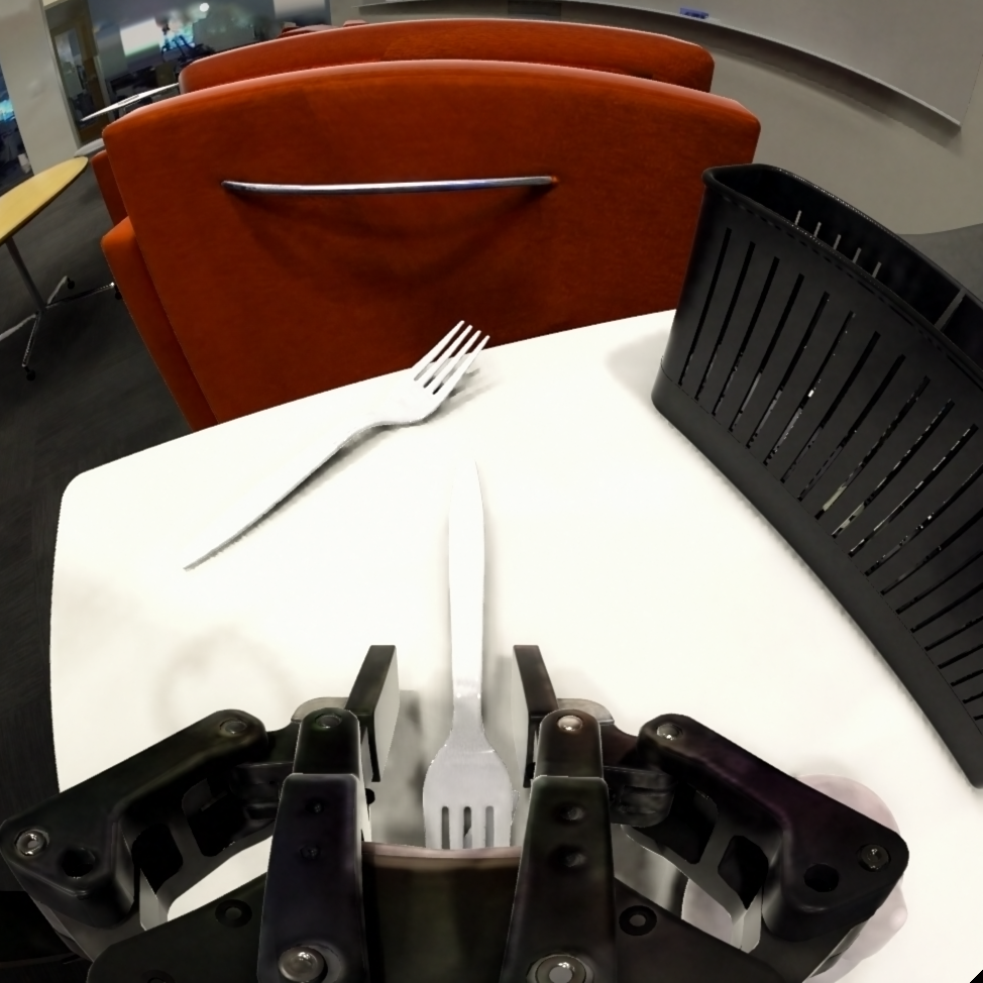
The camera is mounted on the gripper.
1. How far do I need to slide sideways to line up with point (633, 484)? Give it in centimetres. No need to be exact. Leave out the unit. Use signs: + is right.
7
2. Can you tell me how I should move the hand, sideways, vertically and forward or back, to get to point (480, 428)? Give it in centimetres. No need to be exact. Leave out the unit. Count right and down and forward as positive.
(1, -7, 9)
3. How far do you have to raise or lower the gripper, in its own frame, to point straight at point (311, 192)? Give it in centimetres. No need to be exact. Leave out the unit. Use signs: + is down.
-28
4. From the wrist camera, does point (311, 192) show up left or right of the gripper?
left
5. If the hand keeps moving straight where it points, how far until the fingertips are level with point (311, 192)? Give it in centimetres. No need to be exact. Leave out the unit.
28
